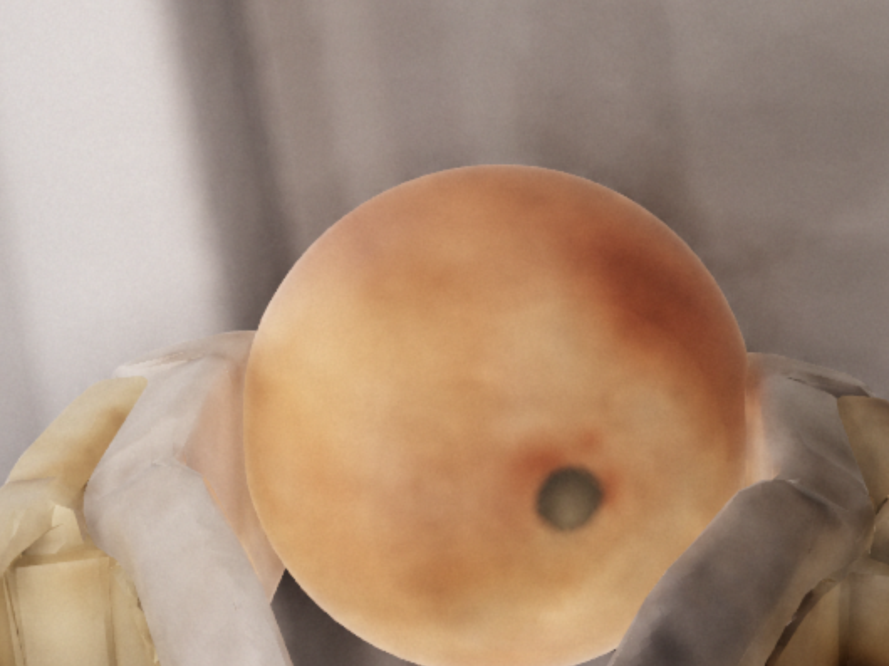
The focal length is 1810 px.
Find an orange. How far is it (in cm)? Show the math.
Location: (420, 494)
Edges: (328, 614), (649, 213)
Apparent size = sqrt((649 - 328)**2 + (614 - 213)**2) = 514 px
Actual size ~ 5.2 cm
Distance = focal length * actual size / apparent size = 1810 * 5.2 / 514 = 18.3 cm
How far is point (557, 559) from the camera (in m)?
0.17
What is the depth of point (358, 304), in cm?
17.6
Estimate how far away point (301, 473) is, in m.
0.18
